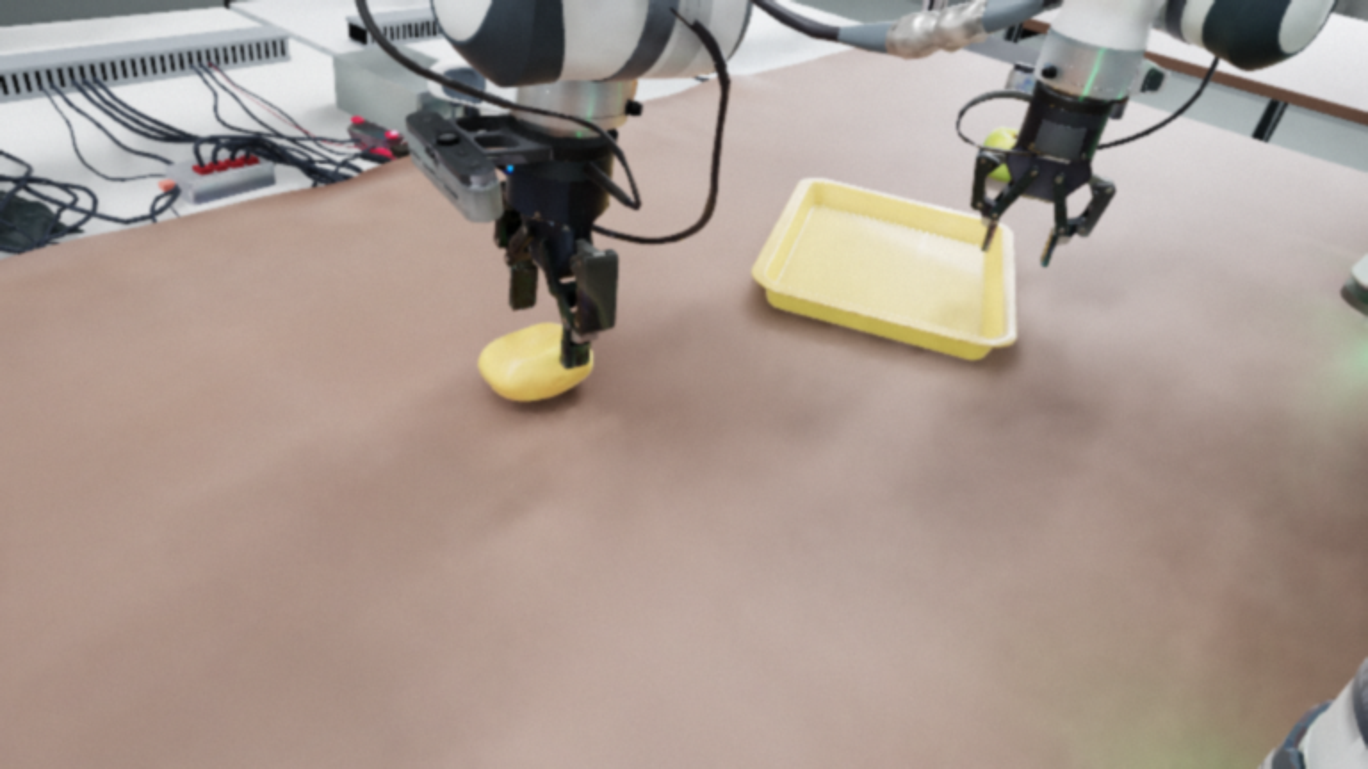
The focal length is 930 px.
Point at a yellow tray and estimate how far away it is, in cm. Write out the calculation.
Position in the image: (934, 285)
Endpoints: (769, 236), (1014, 297)
Size in the image = sqrt((1014 - 769)^2 + (297 - 236)^2) = 252 px
Actual size ≈ 26.4 cm
Distance = focal length * actual size / size in the image = 930 * 26.4 / 252 = 97.4 cm
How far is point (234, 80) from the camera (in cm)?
128.0
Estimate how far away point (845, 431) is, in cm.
78.1
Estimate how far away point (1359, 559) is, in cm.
73.9
